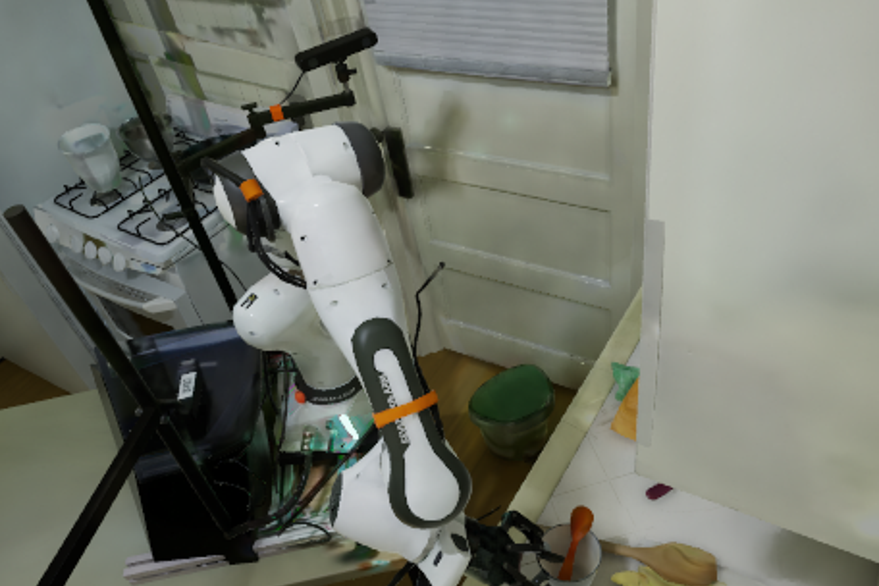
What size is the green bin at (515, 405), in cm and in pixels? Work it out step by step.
Physical span: about 29.2 cm
Edge pixels: (495, 375), (539, 448)
Span in the image = sqrt((539 - 495)^2 + (448 - 375)^2) = 85 px
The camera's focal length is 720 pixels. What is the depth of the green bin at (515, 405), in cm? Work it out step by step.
Depth = focal length * physical span / span in the image = 720 * 29.2 / 85 = 247.3 cm
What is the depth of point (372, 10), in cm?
186.3
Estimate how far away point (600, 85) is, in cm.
166.9
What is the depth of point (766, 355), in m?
0.646
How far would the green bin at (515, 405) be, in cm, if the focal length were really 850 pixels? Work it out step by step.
Depth = focal length * physical span / span in the image = 850 * 29.2 / 85 = 292.0 cm
